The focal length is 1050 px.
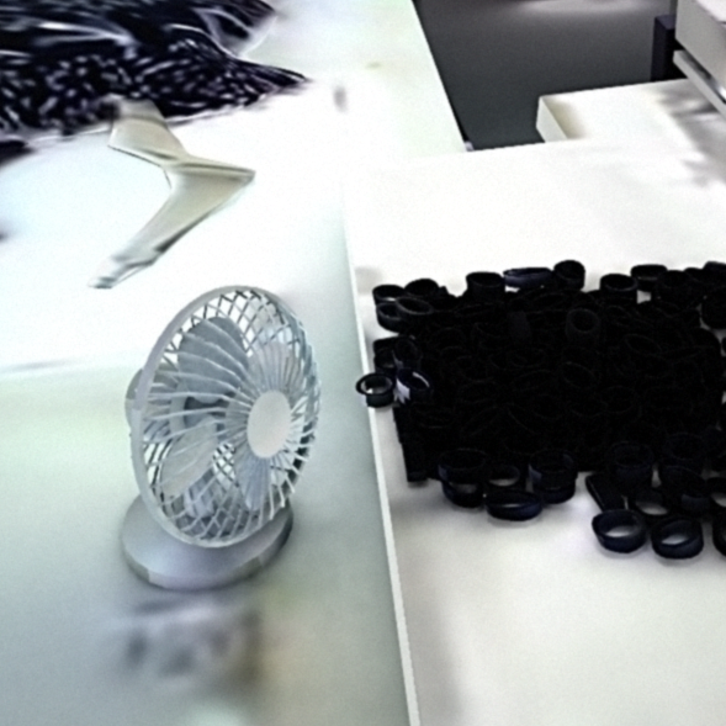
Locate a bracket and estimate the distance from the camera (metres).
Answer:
(210, 190), 1.336 metres

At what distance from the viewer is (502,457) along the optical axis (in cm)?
78.5

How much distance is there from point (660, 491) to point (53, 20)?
149.6cm

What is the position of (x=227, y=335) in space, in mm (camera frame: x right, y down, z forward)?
(-91, -18, 703)

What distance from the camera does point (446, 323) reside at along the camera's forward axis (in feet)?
3.066

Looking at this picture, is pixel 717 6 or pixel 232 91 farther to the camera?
pixel 232 91

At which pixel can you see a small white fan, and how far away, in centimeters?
(252, 507), 74.1 centimeters

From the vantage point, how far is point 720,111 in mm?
1271

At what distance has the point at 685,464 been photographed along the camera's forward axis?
74.3cm

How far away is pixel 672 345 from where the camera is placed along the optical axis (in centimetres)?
87.6

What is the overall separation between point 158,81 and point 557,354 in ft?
3.301

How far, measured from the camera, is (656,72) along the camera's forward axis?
4.828 ft

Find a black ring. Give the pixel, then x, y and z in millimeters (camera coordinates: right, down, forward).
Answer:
(609, 520), at (171, 109, 728)

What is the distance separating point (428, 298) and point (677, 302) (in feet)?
0.721

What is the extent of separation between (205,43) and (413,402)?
3.551 ft

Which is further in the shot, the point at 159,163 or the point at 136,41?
the point at 136,41

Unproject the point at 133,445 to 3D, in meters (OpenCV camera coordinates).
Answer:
(-0.148, 0.053, 0.677)

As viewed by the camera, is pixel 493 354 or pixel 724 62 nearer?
pixel 493 354

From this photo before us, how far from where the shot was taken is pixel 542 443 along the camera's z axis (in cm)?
78.6

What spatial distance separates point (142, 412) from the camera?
0.673 m
